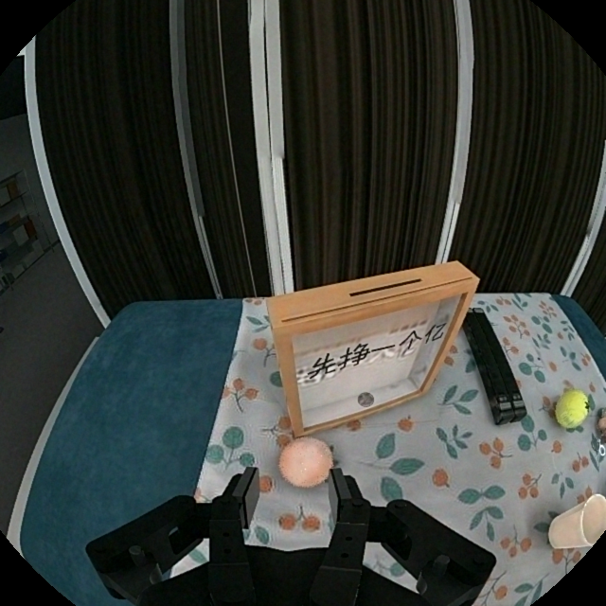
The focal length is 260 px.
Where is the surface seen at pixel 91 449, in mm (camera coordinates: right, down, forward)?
(-365, 252, 294)

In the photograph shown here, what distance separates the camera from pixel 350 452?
31.4 cm

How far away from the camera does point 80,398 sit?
0.371 meters

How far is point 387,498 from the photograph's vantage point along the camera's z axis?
25.5 cm

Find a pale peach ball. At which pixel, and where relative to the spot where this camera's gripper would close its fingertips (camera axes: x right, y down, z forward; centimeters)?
[309, 457], offset (1.2, 6.9, 13.4)

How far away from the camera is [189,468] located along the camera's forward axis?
29.6cm

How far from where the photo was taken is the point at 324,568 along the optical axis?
0.151ft

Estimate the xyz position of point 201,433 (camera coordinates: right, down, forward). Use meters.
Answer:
(-0.155, 0.198, 0.342)

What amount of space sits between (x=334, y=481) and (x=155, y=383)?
419mm

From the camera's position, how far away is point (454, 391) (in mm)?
367

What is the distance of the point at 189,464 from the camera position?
0.301m

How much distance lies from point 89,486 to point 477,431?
0.621 m

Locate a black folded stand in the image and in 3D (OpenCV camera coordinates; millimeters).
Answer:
(497, 370), at (338, 118, 355)

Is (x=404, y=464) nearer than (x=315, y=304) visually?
No

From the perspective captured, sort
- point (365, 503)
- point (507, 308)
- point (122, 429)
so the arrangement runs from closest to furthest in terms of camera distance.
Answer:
point (365, 503) < point (122, 429) < point (507, 308)

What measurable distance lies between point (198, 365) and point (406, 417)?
0.368 m

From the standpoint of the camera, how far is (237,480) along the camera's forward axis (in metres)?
0.118

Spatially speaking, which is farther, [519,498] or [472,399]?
[472,399]

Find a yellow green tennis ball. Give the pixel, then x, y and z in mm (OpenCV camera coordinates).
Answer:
[569, 406], at (439, 171, 242)

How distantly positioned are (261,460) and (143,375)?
0.942 feet
